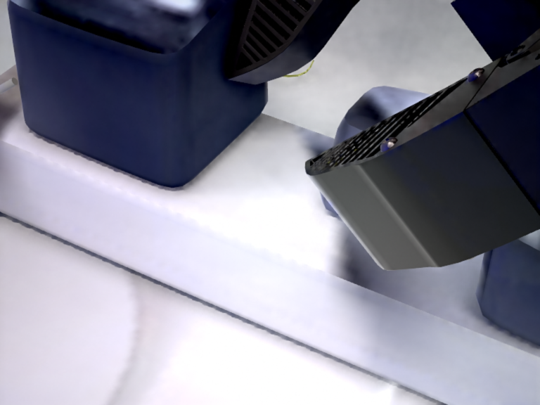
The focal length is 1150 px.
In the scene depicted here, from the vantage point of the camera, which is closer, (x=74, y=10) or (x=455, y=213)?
(x=455, y=213)

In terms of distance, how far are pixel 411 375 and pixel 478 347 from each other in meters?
0.03

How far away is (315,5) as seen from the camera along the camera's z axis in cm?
31.9

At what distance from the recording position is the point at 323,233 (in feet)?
1.05

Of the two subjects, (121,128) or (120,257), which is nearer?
(121,128)

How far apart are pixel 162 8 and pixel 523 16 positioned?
0.10 meters

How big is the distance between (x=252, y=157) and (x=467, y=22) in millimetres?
75

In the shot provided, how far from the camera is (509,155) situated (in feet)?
0.69

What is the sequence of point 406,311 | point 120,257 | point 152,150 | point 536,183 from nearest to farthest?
point 536,183 < point 406,311 < point 152,150 < point 120,257

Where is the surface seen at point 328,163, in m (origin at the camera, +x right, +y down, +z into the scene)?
(0.013, -0.008, 0.249)

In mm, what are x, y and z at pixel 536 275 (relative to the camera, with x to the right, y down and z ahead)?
(63, 17, 274)

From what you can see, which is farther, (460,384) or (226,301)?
(226,301)

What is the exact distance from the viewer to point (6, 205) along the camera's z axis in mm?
363

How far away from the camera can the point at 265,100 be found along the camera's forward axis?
36.0cm

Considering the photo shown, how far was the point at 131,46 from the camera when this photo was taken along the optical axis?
0.30m

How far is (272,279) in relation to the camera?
32.0 cm

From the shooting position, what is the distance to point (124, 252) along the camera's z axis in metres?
0.35

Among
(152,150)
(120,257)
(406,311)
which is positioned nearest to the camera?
(406,311)

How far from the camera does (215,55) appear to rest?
322 mm

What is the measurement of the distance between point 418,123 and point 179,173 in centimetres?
11.7

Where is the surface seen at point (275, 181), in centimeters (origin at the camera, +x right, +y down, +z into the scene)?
(0.2, -0.6, 33.8)

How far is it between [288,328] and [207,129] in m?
0.06

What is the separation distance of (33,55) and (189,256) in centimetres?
7.2
